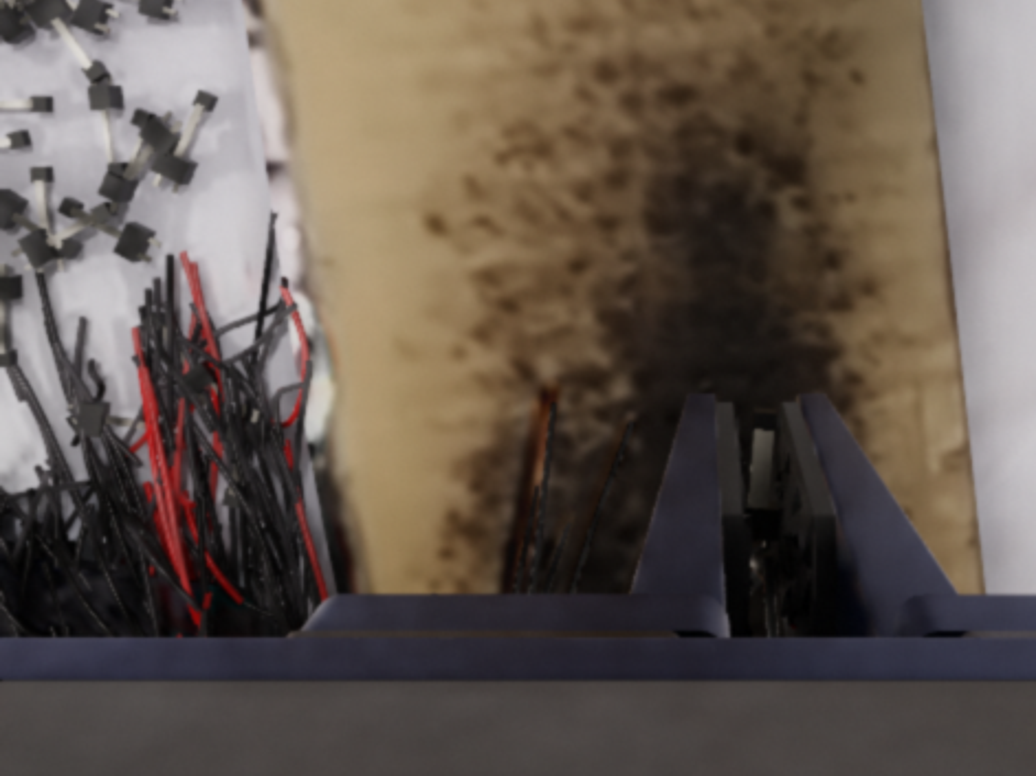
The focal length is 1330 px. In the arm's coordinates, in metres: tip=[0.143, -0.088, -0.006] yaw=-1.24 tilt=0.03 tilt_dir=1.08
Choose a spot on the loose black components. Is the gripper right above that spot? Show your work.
Loose black components: at (100, 12)
Going straight down, the gripper lands at: (749, 407)
Offset right in the image ≈ -0.112 m
Offset up in the image ≈ 0.067 m
Image right, in the arm's axes = (cos(yaw), sin(yaw)) = (cos(-1.24), sin(-1.24)) = (0.325, -0.946)
Image up, in the arm's axes = (-sin(yaw), cos(yaw)) = (0.946, 0.325)
Move = offset right · image right + offset up · image up = -0.112 · (0.325, -0.946) + 0.067 · (0.946, 0.325) = (0.027, 0.128) m
New position = tip + move = (0.143, -0.088) + (0.027, 0.128) = (0.170, 0.040) m
Length of the move = √(0.027² + 0.128²) = 0.131 m
Lined up (within 0.02 m)? 0.131 ≥ 0.02, so no
